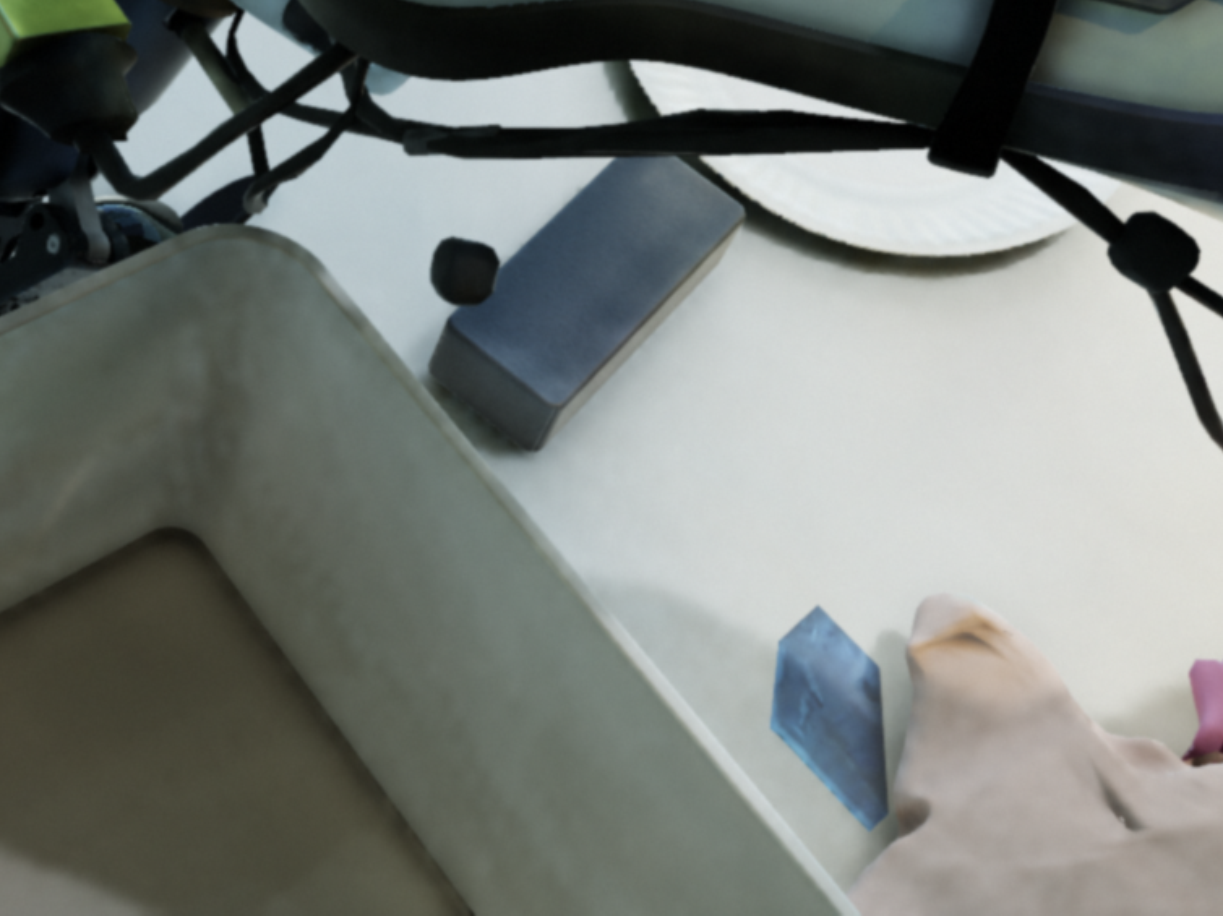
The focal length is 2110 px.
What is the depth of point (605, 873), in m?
0.56
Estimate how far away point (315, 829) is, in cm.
64.3
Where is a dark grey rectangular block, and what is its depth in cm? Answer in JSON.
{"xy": [526, 389], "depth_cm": 71.6}
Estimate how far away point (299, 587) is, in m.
0.64
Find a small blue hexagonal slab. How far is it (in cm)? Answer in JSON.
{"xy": [815, 693], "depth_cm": 70.5}
